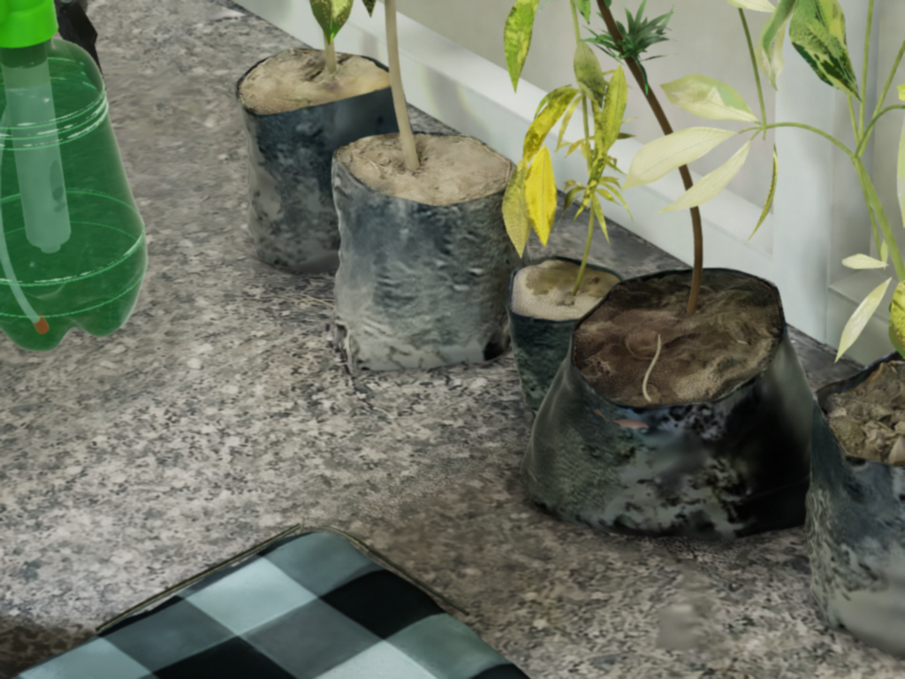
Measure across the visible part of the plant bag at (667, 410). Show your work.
True span ~ 15.1 cm
Edge pixels: (662, 537), (673, 268)
Apparent span = sqrt((673 - 662)**2 + (537 - 268)**2) = 269 px
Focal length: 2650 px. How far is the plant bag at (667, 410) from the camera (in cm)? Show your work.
Distance from the camera = focal length * true span / apparent span = 2650 * 15.1 / 269 = 148.8 cm
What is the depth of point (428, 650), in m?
1.303
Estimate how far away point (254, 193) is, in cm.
168.8
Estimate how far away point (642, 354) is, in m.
1.407
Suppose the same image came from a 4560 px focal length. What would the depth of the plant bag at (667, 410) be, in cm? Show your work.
Distance from the camera = focal length * true span / apparent span = 4560 * 15.1 / 269 = 256.0 cm
